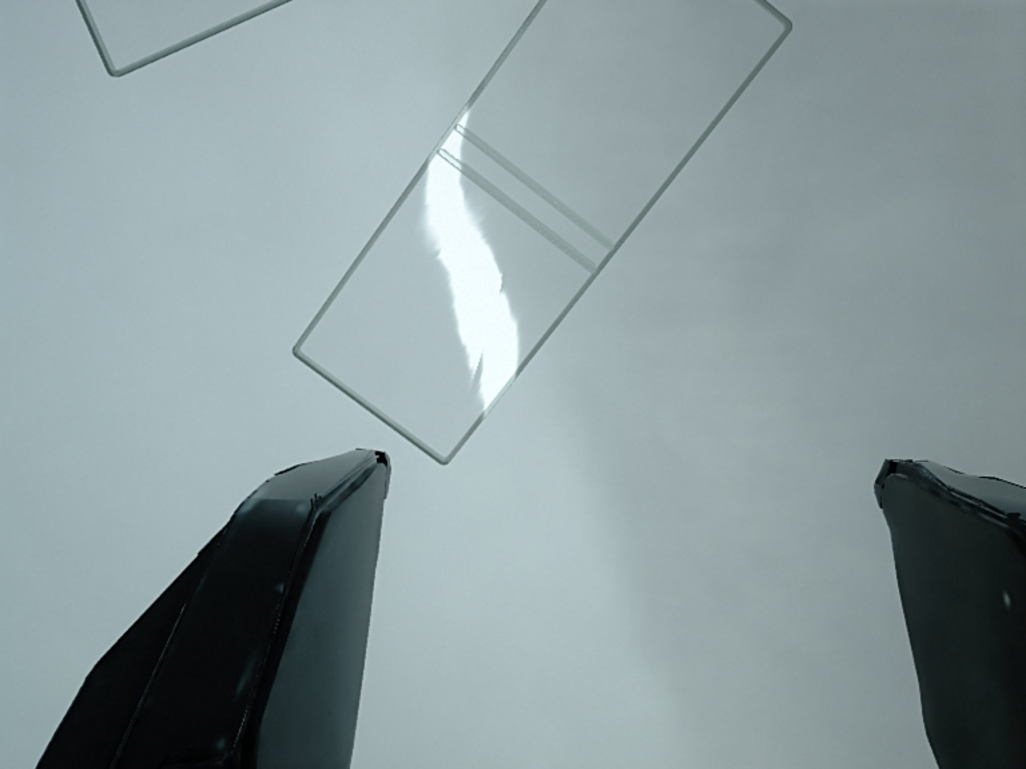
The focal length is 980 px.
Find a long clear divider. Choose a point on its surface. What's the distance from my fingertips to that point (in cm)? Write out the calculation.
Where the fingertips would meet: pixel (628, 467), depth ≈ 10.9 cm
Long clear divider: pixel (477, 310), depth ≈ 19.7 cm
Ahead = object depth − fingertip depth = 19.7 − 10.9 = 8.8 cm
Right of the fingertips ≈ -2.0 cm
Down from the fingertips ≈ -2.4 cm
Total distance = √(ahead² + right² + down²) = √(8.8² + (-2.0)² + (-2.4)²) = 9.3 cm
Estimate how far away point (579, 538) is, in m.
0.21
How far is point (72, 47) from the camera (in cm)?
19.6
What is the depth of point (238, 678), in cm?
6.2
